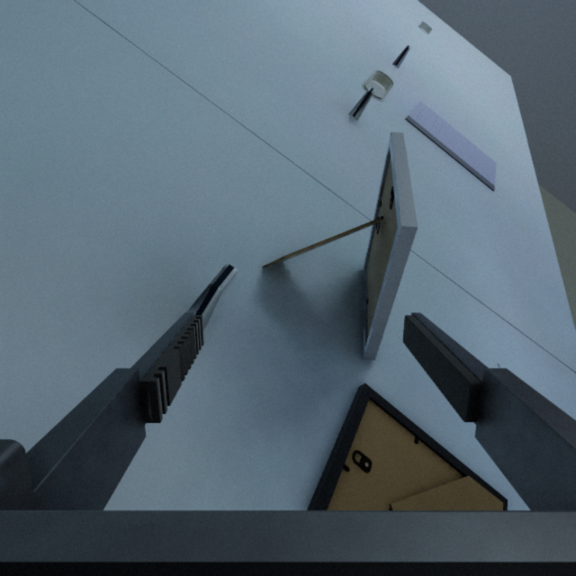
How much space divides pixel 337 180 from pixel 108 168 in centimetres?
36.2

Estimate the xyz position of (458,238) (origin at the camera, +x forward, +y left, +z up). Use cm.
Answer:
(72.2, -33.1, 9.5)

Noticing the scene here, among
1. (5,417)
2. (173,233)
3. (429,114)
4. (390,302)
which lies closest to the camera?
(5,417)

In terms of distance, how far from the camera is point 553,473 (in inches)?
2.68

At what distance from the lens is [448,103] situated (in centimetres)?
126.1

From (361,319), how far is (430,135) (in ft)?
2.392

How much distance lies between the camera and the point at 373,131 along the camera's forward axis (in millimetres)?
821

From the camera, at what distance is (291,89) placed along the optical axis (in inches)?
29.27

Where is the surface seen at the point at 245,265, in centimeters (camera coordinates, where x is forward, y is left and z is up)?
(42.8, 4.9, 2.6)

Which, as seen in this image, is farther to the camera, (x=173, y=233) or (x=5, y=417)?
(x=173, y=233)

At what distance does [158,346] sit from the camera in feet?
0.378

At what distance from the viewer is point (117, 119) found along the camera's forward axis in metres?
0.463

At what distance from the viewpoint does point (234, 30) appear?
77.5 centimetres

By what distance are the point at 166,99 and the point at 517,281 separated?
0.713 meters

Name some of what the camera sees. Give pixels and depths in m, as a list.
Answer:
- pale lavender rectangular slab (422, 121): 1.013 m

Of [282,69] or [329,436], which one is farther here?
[282,69]

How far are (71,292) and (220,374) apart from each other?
14.6 cm

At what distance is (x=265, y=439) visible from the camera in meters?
0.326
